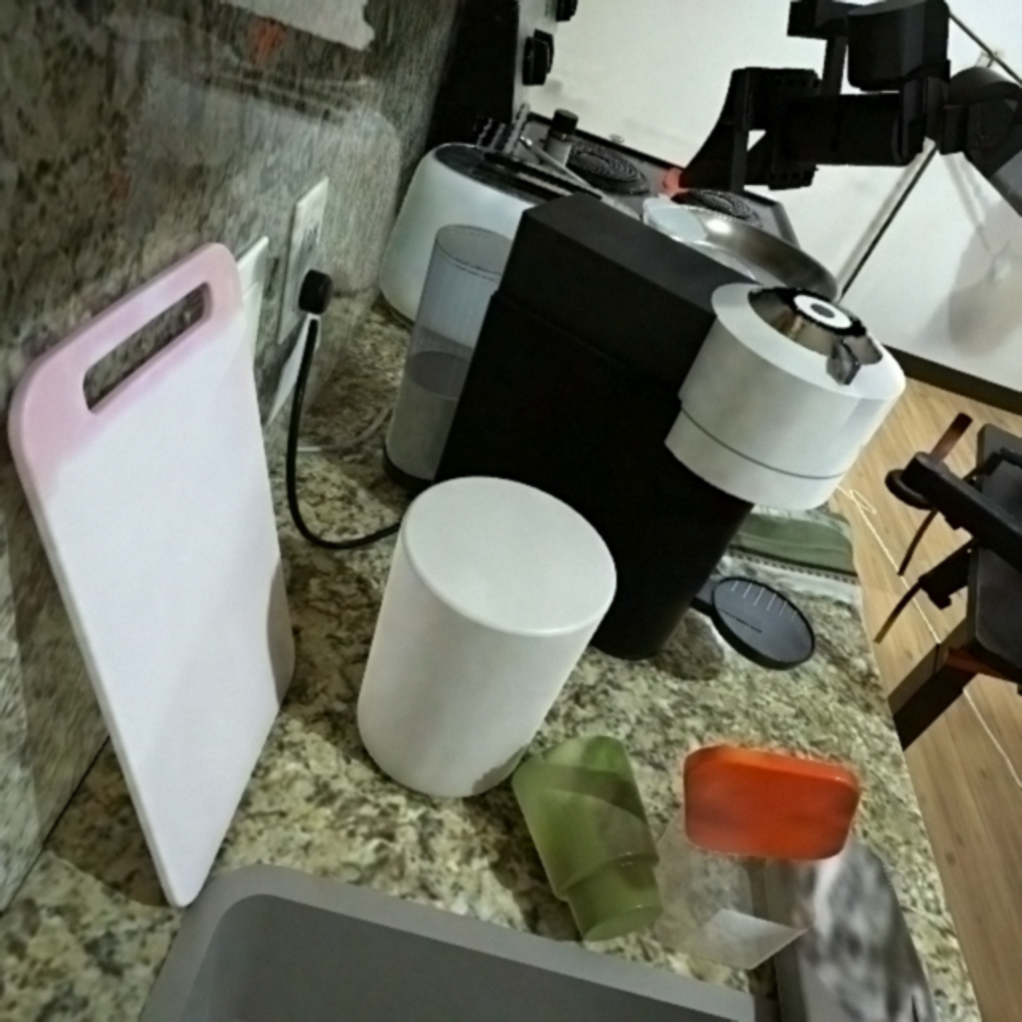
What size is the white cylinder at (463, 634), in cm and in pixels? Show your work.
Physical size ≈ 20.9 cm
Edge pixels: (384, 771), (546, 493)
Apparent size = √((546 - 384)² + (771 - 493)²) = 322 px
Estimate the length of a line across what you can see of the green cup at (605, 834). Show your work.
Physical size ≈ 7.0 cm
Edge pixels: (539, 856), (648, 820)
Apparent size = √((648 - 539)² + (856 - 820)²) = 115 px
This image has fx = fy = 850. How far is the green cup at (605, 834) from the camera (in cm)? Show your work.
Distance from the camera = focal length × physical size / apparent size = 850 × 7.0 / 115 = 51.7 cm
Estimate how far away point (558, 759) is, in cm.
53.1
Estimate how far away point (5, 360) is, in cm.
28.5
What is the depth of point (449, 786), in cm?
55.2
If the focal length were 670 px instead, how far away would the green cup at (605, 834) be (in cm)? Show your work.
Distance from the camera = focal length × physical size / apparent size = 670 × 7.0 / 115 = 40.8 cm
